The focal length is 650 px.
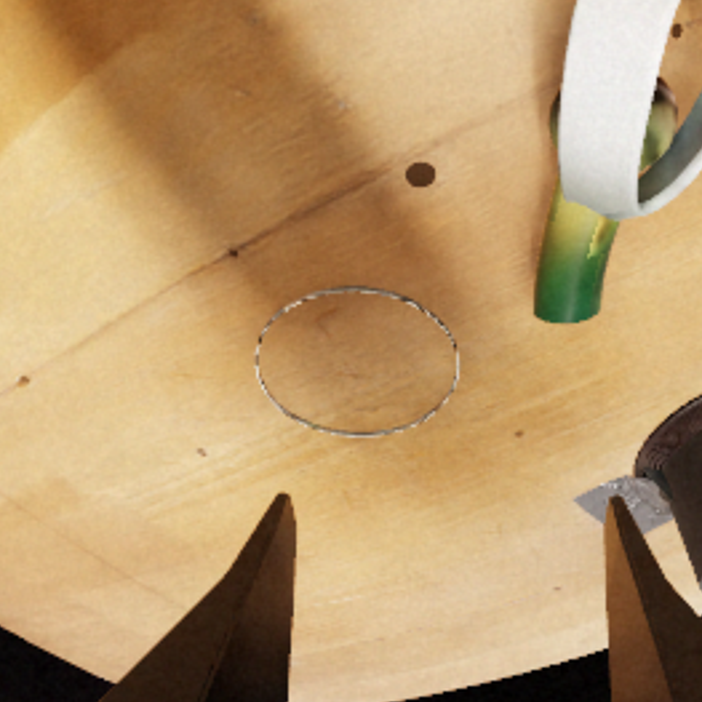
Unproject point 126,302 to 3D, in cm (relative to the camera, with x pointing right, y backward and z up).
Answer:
(-8.5, -23.6, 1.6)

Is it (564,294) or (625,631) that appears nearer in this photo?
(625,631)

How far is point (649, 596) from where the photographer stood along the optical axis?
109 millimetres

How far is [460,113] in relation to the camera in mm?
179

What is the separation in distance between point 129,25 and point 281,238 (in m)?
0.09

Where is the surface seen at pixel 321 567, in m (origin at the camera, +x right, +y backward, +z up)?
(-0.020, -0.364, -0.125)

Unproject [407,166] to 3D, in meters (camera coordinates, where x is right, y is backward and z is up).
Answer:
(0.016, -0.193, 0.056)

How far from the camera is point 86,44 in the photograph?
6.66 inches

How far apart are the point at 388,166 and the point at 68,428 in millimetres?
199

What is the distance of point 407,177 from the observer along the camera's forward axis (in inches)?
7.69

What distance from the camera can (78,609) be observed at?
17.33 inches

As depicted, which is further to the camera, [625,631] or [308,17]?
[308,17]

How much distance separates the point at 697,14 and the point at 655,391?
0.531 feet

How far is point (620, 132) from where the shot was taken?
0.14 m

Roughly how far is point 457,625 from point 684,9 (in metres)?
0.40

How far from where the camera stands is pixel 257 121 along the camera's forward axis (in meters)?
0.18

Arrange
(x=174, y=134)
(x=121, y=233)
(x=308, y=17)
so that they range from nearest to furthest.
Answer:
(x=308, y=17) → (x=174, y=134) → (x=121, y=233)

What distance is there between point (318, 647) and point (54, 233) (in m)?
0.36

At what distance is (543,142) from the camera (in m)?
0.18

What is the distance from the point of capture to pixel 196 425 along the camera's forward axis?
0.28m

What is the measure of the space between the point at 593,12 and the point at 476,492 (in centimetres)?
24.0

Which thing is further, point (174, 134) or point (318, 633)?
point (318, 633)

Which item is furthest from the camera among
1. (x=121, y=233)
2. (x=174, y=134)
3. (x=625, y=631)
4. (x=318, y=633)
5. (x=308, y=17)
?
(x=318, y=633)
